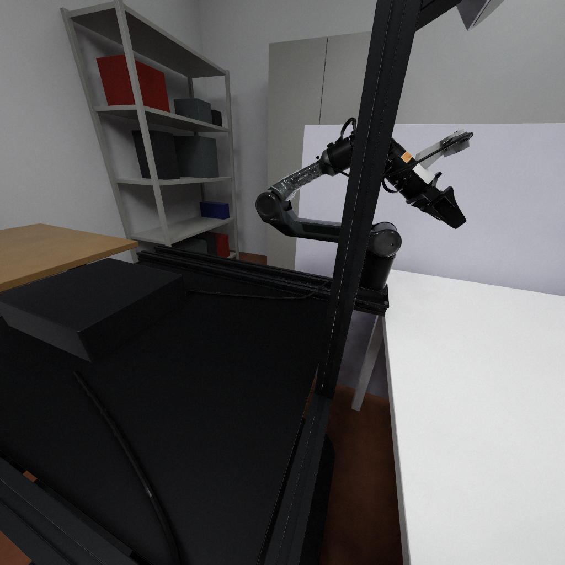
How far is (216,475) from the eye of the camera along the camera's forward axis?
0.840 ft

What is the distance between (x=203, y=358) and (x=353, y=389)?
1095 millimetres

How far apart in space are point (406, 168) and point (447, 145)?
5.5 cm

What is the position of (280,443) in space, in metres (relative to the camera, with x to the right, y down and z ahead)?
(-0.002, 0.206, 0.288)

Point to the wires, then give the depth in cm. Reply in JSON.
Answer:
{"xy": [202, 292], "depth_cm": 60.1}

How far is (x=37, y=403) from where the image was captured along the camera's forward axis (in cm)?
32.2

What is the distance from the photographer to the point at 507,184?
655 mm

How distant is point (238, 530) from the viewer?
21.8 cm

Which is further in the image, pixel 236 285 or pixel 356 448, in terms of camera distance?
pixel 356 448

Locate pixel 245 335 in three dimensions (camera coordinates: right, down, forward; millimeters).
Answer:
(-76, 110, 465)

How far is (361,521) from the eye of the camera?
784 millimetres

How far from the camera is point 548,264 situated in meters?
0.70

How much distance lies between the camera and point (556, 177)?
61.7 centimetres

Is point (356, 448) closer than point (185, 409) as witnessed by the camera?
No

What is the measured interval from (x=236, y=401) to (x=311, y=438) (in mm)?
116

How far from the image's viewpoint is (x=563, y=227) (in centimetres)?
65.5

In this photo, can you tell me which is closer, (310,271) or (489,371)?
(489,371)

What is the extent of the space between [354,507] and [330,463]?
227 millimetres
